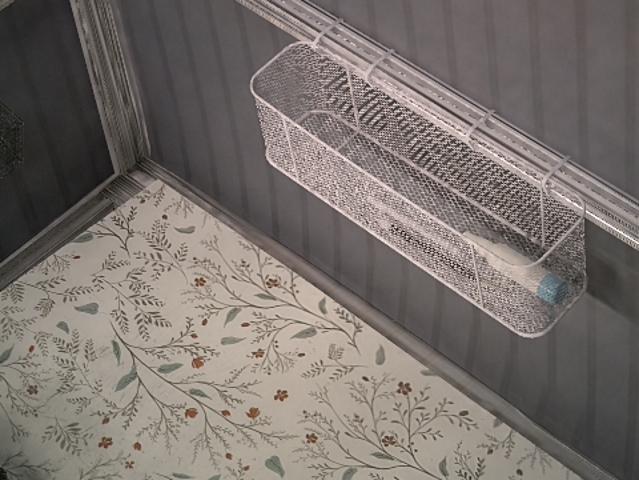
### How far into the scene is the white mesh basket at (501, 318), counting from the camera? In metres, please.
1.79 meters.

### How far back from the lens is the spot at pixel (577, 107)? In metres, please.
1.70 meters.

### Distance from camera to the spot at pixel (585, 454): does it exceed 1 meter? Write 1 for yes and 0 for no.
1

### Next, the distance between the spot at pixel (207, 458) and the white mesh basket at (501, 318). In metres, please.
0.51 meters.

### Determine whether the spot at pixel (449, 334) is located at a distance greater than 5.4 meters from the camera. Write 1 for yes and 0 for no.
0

### Would the spot at pixel (495, 115) be farther from the viewpoint than the spot at pixel (177, 119)? Write 1 for yes and 0 for no.
0

### What's the straight distance from the spot at pixel (585, 454) over to the spot at pixel (449, 334)? In metres, please.
0.22 meters.

